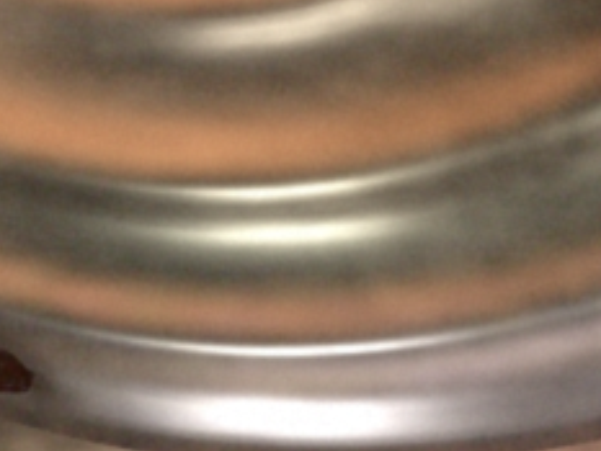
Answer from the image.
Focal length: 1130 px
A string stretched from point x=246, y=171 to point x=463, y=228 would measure 1.3 centimetres.
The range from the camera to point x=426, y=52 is 6.3 centimetres.
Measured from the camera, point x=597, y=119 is 6.1 centimetres away.
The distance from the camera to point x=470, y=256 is 6.6 centimetres.
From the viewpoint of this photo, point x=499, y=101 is 6.3 centimetres away.
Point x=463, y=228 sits 6.6 centimetres from the camera.
